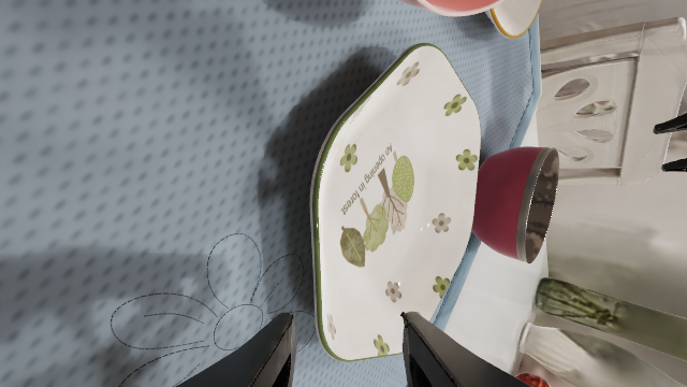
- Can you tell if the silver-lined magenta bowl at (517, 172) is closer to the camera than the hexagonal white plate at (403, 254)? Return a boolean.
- False
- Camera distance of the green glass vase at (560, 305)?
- 81.1 cm from the camera.
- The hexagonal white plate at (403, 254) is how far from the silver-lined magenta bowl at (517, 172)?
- Estimated: 14.4 cm.
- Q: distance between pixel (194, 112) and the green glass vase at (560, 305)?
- It's about 91.6 cm.
